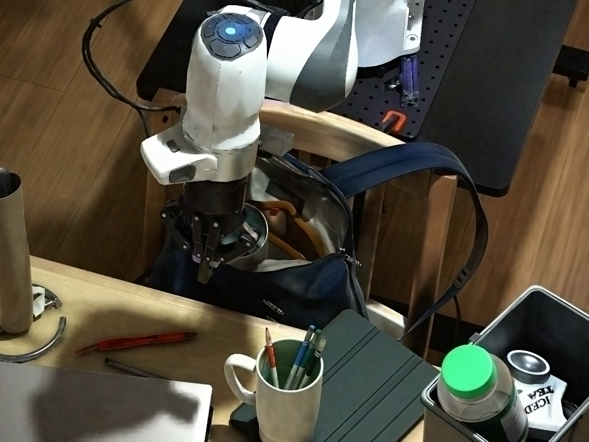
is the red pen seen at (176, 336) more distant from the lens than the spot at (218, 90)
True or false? true
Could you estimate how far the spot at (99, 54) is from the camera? About 12.8 ft from the camera.
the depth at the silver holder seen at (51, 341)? It's roughly 7.9 ft from the lens.
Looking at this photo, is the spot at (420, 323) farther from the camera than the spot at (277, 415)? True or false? true
